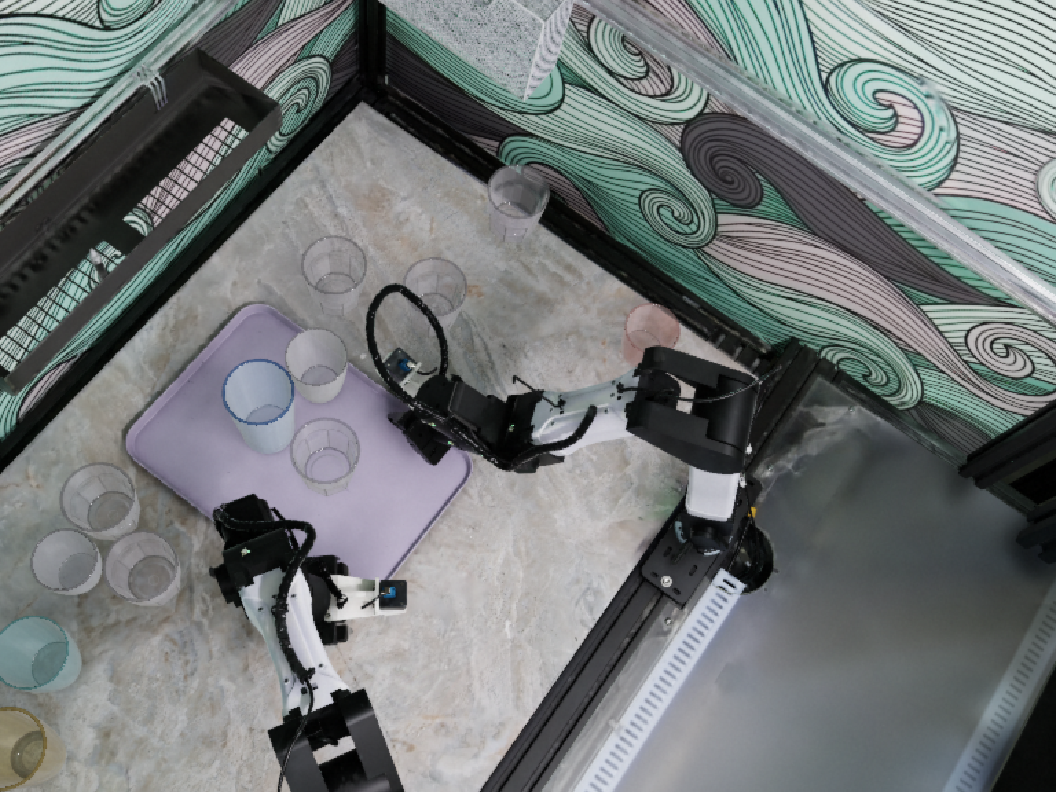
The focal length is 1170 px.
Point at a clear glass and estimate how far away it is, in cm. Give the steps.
Position in the image: (333, 469)
Opposite edges: (291, 440), (355, 468)
Apparent size = √((355 − 291)² + (468 − 440)²) = 70 px
Real size ≈ 8.5 cm
Distance from the camera = focal length × real size ÷ apparent size = 1170 × 8.5 ÷ 70 = 142.1 cm
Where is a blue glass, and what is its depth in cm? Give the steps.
Position in the image: (248, 391)
Opposite edges: (225, 406), (293, 406)
Apparent size = 293 − 225 = 68 px
Real size ≈ 8.4 cm
Distance from the camera = focal length × real size ÷ apparent size = 1170 × 8.4 ÷ 68 = 144.5 cm
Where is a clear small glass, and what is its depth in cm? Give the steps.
Position in the image: (528, 200)
Opposite edges: (514, 241), (520, 163)
Apparent size = √((520 − 514)² + (241 − 163)²) = 78 px
Real size ≈ 10.9 cm
Distance from the camera = focal length × real size ÷ apparent size = 1170 × 10.9 ÷ 78 = 163.5 cm
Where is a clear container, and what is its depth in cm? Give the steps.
Position in the image: (338, 288)
Opposite edges: (334, 235), (334, 314)
Apparent size = 314 − 235 = 79 px
Real size ≈ 10.9 cm
Distance from the camera = focal length × real size ÷ apparent size = 1170 × 10.9 ÷ 79 = 161.4 cm
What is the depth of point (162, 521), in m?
1.448
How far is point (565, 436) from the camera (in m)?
1.267
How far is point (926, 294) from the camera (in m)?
1.405
